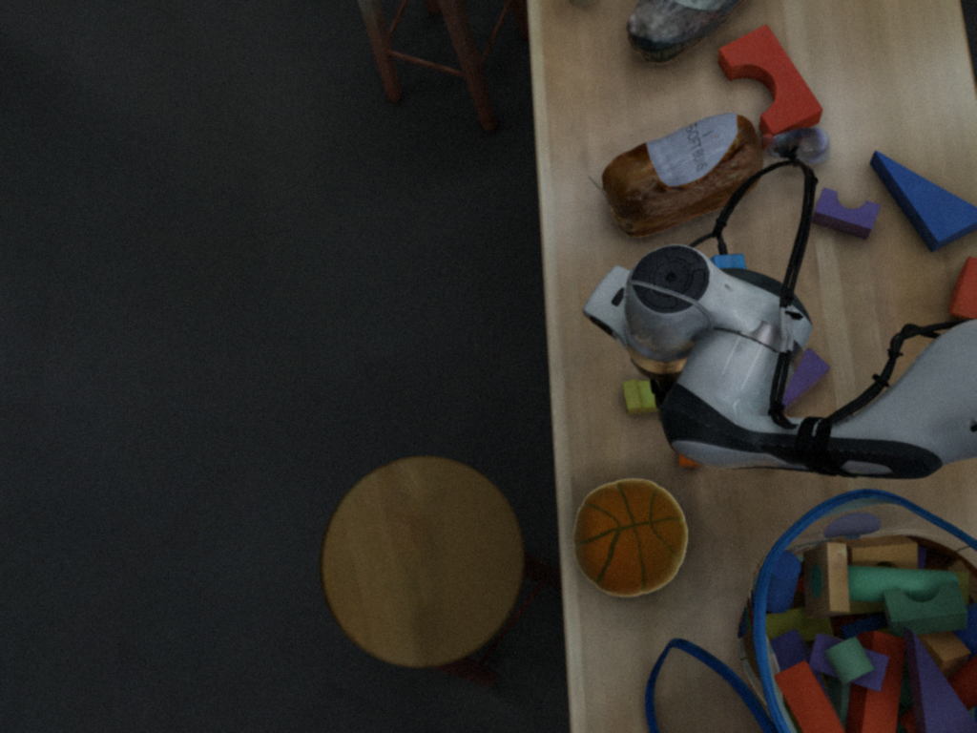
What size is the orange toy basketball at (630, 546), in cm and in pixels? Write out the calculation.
True size ≈ 13.8 cm
Edges: (630, 479), (630, 596)
Size in pixels = 596 - 479 = 117 px
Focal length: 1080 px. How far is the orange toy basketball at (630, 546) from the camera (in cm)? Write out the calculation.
Depth = focal length * true size / size in pixels = 1080 * 13.8 / 117 = 127.4 cm
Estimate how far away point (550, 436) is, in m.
2.442
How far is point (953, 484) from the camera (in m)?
1.321
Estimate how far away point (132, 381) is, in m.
2.622
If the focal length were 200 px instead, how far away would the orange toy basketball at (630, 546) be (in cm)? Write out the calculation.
Depth = focal length * true size / size in pixels = 200 * 13.8 / 117 = 23.6 cm
